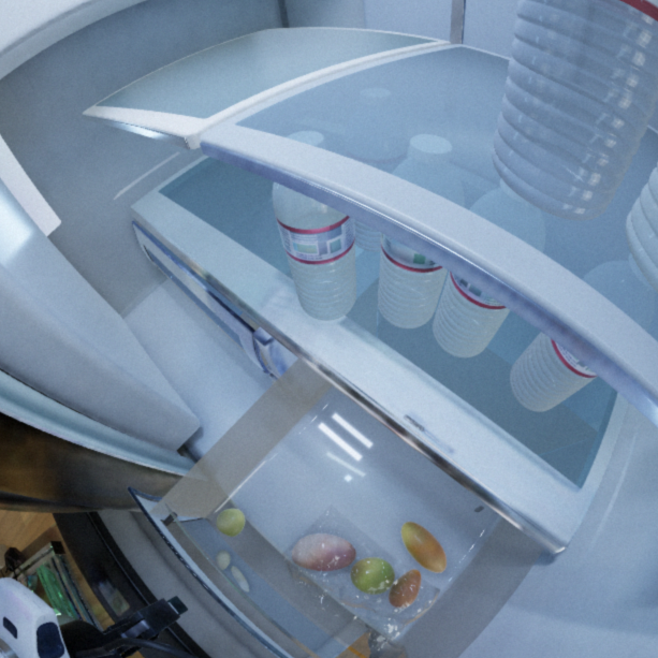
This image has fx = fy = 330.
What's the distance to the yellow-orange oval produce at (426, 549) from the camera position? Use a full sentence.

Looking through the camera, the yellow-orange oval produce at (426, 549) is about 33.6 centimetres away.

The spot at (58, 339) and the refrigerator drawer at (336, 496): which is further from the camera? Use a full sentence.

Measured from the camera, the farther of the spot at (58, 339) and the refrigerator drawer at (336, 496) is the refrigerator drawer at (336, 496).

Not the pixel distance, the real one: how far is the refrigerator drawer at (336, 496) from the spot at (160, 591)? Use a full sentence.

In the real scene, the refrigerator drawer at (336, 496) and the spot at (160, 591) are separated by 43.8 centimetres, point to point.

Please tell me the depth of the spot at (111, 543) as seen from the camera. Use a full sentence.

The spot at (111, 543) has a depth from the camera of 43.5 centimetres.

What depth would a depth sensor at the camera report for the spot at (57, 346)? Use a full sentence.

From the lens, the spot at (57, 346) is about 21.7 centimetres away.

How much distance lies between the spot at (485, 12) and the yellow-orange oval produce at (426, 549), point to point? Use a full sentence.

As the crow flies, the spot at (485, 12) to the yellow-orange oval produce at (426, 549) is 70.3 centimetres.

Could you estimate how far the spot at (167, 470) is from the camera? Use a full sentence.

The photo places the spot at (167, 470) at a depth of 34.7 centimetres.

